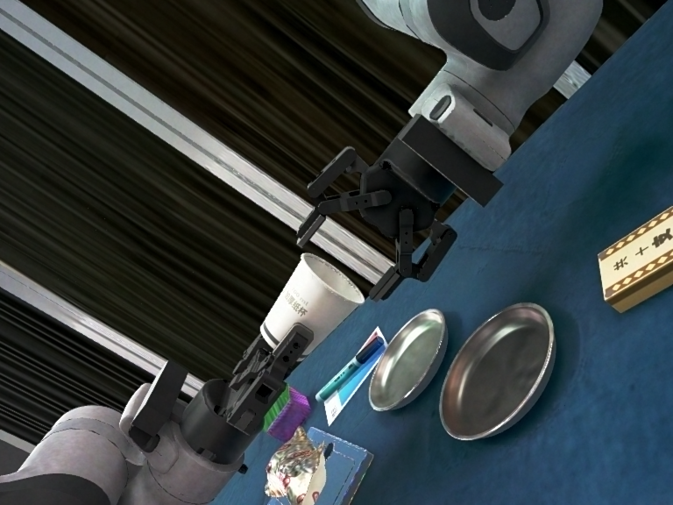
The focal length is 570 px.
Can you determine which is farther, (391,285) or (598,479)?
(391,285)

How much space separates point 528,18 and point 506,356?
286 millimetres

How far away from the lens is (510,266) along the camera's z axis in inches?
24.46

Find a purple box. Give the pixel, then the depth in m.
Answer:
(298,415), 0.874 m

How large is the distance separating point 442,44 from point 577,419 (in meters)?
0.300

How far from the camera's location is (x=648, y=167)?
0.514 metres

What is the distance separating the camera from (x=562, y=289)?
514mm

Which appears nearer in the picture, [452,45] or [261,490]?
[452,45]

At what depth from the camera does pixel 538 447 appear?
419 millimetres

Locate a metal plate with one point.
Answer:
(506, 380)

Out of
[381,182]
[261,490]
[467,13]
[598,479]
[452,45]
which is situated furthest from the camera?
[261,490]

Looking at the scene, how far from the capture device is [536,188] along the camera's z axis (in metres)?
0.685

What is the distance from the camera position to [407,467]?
55.3cm

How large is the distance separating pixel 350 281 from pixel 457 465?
0.646ft

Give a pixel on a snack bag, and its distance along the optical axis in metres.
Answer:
(304, 483), 0.625 metres

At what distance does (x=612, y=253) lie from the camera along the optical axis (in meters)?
0.452

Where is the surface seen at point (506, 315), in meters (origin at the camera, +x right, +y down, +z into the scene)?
(0.161, 0.059, 0.539)

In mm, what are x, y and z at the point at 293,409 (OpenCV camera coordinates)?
(-66, 240, 871)

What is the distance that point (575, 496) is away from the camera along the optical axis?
36.5 centimetres

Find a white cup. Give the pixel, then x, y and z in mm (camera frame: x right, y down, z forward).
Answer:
(317, 289), at (-17, 33, 512)

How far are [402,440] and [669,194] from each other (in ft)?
1.118

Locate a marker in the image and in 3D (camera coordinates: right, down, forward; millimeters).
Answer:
[353, 363], at (24, 156, 802)
